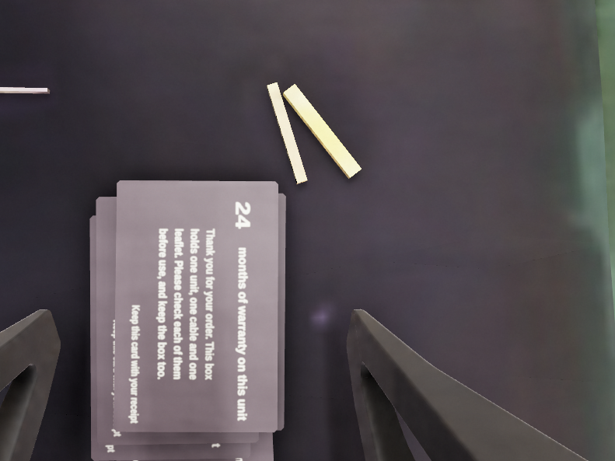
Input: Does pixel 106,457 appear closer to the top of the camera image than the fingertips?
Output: no
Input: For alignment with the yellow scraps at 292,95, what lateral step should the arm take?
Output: right by 2.9 cm
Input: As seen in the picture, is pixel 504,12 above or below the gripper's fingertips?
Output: above
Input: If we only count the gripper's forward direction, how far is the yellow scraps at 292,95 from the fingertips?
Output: about 6.9 cm
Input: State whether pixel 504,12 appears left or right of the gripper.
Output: right
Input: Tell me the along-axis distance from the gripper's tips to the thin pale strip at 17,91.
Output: about 7.0 cm
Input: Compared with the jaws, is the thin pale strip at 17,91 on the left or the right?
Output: left
